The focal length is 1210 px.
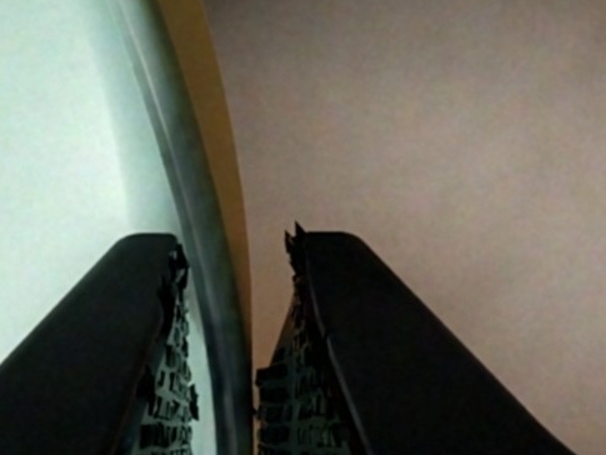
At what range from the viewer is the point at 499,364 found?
16.7cm

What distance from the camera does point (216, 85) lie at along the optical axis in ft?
0.227

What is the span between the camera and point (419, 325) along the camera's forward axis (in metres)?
0.060

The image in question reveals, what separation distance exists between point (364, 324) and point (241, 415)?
12 mm

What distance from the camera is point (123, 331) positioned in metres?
0.059

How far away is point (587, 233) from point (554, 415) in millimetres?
35

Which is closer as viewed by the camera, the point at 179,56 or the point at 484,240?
the point at 179,56

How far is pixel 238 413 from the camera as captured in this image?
0.224 ft

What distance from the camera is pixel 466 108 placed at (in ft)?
0.455

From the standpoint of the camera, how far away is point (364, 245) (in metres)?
0.075

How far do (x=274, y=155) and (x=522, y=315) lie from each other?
0.128 ft

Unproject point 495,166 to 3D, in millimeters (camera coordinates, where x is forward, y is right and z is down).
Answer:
(143, 23, -7)

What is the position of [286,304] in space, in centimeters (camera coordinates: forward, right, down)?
(17.0, -0.2, 1.1)

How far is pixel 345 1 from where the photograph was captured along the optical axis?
0.133 meters

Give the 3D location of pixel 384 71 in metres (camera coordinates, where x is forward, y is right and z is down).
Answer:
(0.138, 0.009, -0.018)

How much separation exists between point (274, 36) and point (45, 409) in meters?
0.095

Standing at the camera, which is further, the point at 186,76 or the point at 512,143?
the point at 512,143

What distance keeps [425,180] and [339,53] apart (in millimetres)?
20

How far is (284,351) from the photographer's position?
0.078 m
